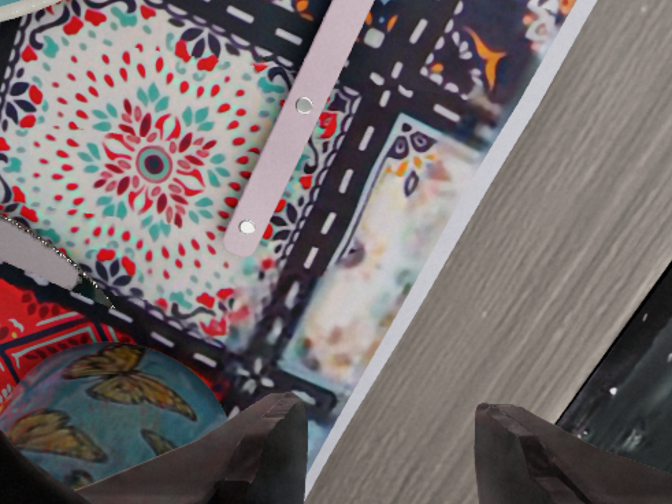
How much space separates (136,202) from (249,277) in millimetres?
46

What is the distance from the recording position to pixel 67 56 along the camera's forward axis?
294 millimetres

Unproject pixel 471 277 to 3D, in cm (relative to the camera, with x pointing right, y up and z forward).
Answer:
(4.8, -0.9, 32.1)

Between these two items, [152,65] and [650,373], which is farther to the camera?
[650,373]

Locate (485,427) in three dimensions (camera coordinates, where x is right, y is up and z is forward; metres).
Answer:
(0.021, -0.025, 0.126)

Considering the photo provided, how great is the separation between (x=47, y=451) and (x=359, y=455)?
128 mm

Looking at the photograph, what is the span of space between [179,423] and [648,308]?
0.167 meters

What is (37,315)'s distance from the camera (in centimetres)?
33.0

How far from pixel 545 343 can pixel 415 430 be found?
2.35 inches

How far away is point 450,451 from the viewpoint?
1.136 ft

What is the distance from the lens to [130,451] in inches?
10.74

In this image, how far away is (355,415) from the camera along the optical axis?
343 mm

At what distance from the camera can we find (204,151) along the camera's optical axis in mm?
305

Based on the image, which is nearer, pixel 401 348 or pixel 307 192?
pixel 307 192

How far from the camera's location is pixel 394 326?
1.073ft

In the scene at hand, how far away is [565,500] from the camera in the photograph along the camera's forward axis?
0.268 feet

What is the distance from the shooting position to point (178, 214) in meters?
0.314

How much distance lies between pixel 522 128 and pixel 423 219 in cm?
4.5

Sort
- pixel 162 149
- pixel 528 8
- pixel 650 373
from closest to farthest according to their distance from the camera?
pixel 528 8
pixel 162 149
pixel 650 373

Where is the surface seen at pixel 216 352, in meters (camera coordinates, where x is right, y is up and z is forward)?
(-0.043, -0.037, 0.333)

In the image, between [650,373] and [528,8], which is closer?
[528,8]

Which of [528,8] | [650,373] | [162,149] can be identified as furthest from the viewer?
[650,373]

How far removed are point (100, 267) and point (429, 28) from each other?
140 mm
